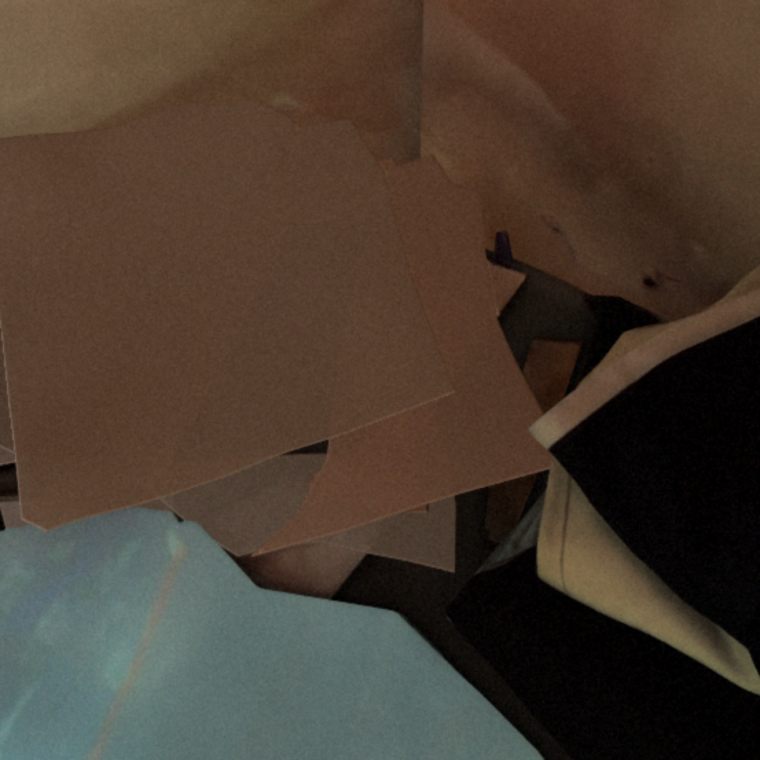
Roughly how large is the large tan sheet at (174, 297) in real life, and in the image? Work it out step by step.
True size ~ 28.3 cm
Edges: (1, 335), (403, 248)
Apparent size = sqrt((403 - 1)**2 + (335 - 248)**2) = 411 px
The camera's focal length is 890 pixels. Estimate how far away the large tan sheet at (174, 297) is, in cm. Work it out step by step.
Depth = focal length * true size / apparent size = 890 * 28.3 / 411 = 61.3 cm
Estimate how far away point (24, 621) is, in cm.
56.1
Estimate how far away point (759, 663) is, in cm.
38.5
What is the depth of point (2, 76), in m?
0.665
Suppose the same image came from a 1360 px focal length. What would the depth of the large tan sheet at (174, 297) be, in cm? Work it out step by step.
Depth = focal length * true size / apparent size = 1360 * 28.3 / 411 = 93.6 cm
